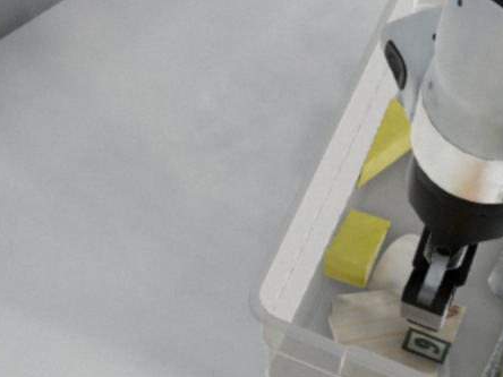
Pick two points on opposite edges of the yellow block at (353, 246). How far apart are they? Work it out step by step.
Physical size ≈ 3.2 cm
Opposite edges: (334, 238), (377, 256)
Size in pixels = √((377 − 334)² + (256 − 238)²) = 47 px
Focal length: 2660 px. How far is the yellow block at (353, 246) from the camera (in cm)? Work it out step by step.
Depth = focal length × physical size ÷ size in pixels = 2660 × 3.2 ÷ 47 = 181.1 cm
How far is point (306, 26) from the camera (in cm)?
189.7
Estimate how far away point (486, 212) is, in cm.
155.0
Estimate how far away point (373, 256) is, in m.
1.768
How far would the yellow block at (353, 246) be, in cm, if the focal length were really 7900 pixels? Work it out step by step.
Depth = focal length × physical size ÷ size in pixels = 7900 × 3.2 ÷ 47 = 537.9 cm
